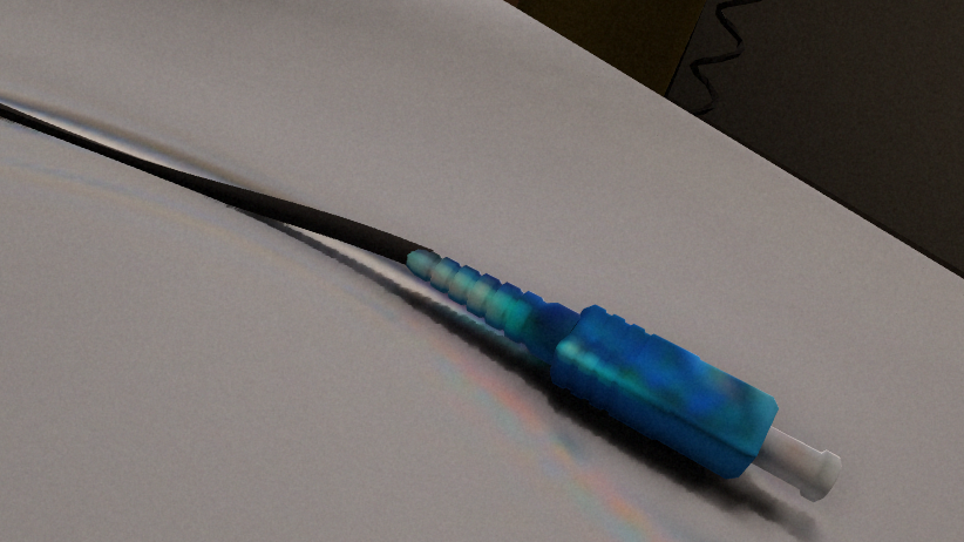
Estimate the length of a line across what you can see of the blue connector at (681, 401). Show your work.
Real span ≈ 5.4 cm
Edges: (407, 254), (834, 483)
Span in pixels = √((834 - 407)² + (483 - 254)²) = 485 px
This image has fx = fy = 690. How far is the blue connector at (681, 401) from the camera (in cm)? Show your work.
Depth = focal length · real span / span in pixels = 690 · 5.4 / 485 = 7.7 cm
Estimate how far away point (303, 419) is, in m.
0.072
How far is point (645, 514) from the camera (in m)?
0.072
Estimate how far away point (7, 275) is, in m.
0.080
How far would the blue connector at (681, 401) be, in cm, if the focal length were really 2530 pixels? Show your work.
Depth = focal length · real span / span in pixels = 2530 · 5.4 / 485 = 28.2 cm
